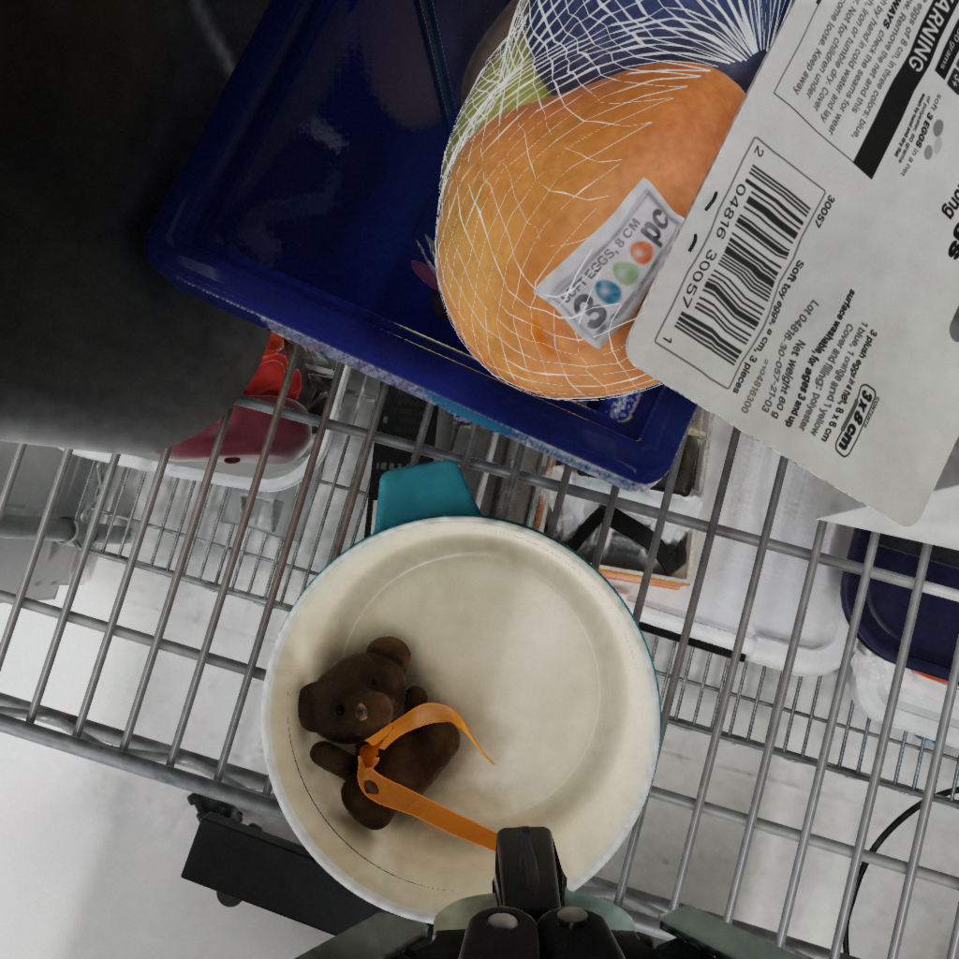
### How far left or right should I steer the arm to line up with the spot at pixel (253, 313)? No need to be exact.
Left 0.06 m

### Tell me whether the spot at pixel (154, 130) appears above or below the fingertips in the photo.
Above

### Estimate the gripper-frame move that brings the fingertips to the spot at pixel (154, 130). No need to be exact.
Left 0.09 m, then up 0.17 m, then forward 0.01 m

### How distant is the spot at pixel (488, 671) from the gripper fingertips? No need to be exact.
Around 0.13 m

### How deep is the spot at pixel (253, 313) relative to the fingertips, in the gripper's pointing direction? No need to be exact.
Around 0.01 m

